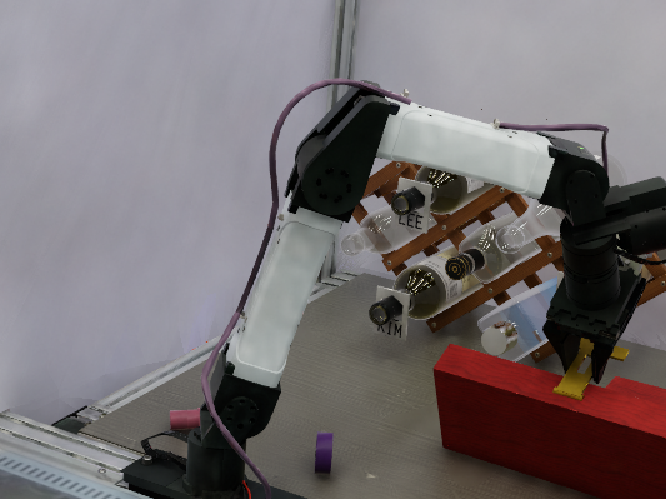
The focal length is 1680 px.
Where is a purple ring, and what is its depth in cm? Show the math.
Position in the image: (321, 467)
Endpoints: (322, 475), (325, 432)
Apparent span = √((325 − 322)² + (475 − 432)²) = 43 px
True span ≈ 4.7 cm
Depth = focal length × true span ÷ apparent span = 1680 × 4.7 ÷ 43 = 183.6 cm
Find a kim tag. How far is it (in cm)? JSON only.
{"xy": [381, 293], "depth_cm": 220.0}
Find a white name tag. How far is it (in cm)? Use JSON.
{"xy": [422, 219], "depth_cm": 217.7}
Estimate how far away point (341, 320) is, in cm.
235.0
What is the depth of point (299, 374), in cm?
216.1
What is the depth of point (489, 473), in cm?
193.2
